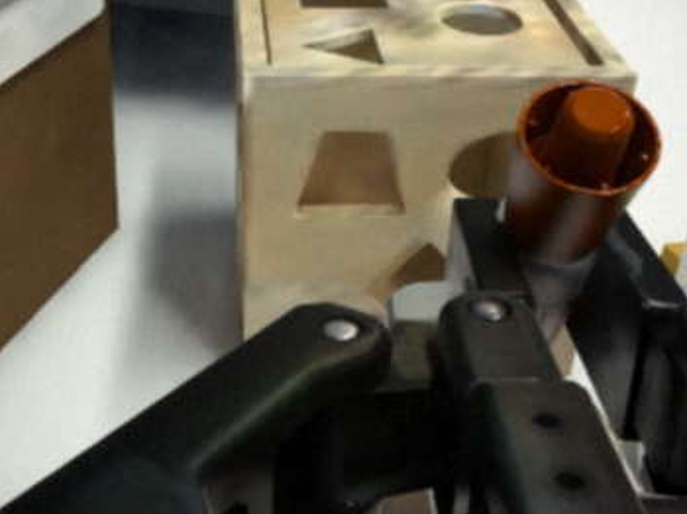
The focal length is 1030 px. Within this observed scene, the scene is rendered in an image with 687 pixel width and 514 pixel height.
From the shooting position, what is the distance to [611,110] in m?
0.133

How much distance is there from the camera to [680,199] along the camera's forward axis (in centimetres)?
58.0

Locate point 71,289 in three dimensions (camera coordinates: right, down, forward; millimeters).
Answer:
(-128, 15, 480)

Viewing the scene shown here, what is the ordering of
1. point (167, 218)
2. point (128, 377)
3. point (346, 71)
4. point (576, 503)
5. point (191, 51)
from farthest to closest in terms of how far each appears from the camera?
1. point (191, 51)
2. point (167, 218)
3. point (128, 377)
4. point (346, 71)
5. point (576, 503)

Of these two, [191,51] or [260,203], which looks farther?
[191,51]

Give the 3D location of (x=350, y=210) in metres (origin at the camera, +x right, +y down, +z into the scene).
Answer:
(0.003, -0.018, 0.394)

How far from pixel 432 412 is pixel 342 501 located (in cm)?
1.5

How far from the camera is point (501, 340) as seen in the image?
120mm

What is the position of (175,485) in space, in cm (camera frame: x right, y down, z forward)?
(-1.5, 2.1, 9.4)

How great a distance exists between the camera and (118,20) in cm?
75.1

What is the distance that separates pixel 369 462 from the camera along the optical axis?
0.402 feet

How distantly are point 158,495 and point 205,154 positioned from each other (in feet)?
1.678

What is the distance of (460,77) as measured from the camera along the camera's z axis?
0.363 m

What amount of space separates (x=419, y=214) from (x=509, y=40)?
7.7 cm

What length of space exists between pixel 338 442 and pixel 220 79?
1.897 feet

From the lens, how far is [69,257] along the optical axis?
18.90 inches

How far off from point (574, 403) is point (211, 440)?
35mm

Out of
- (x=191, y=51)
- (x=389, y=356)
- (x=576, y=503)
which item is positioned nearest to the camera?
(x=576, y=503)

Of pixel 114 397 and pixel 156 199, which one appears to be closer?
pixel 114 397

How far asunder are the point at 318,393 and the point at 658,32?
2.402 ft

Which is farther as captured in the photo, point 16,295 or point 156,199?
point 156,199

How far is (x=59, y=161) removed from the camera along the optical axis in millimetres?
450

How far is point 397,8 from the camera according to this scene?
0.424 m
